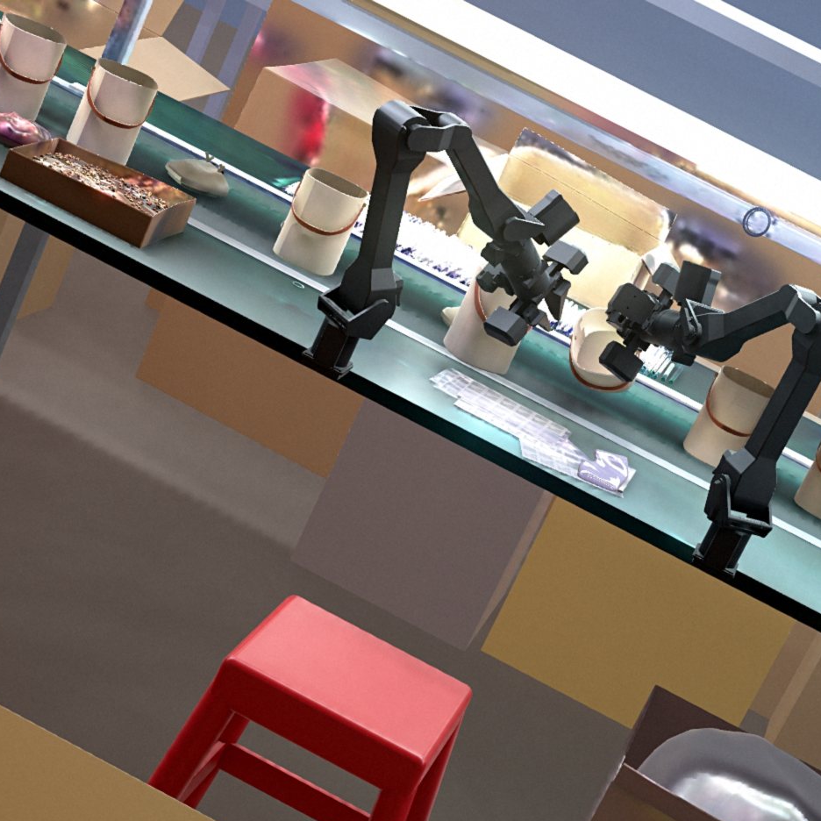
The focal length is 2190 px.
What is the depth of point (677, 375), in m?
3.975
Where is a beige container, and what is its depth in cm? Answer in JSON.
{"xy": [334, 214], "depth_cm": 350.3}
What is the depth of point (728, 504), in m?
3.018
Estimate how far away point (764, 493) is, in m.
3.050
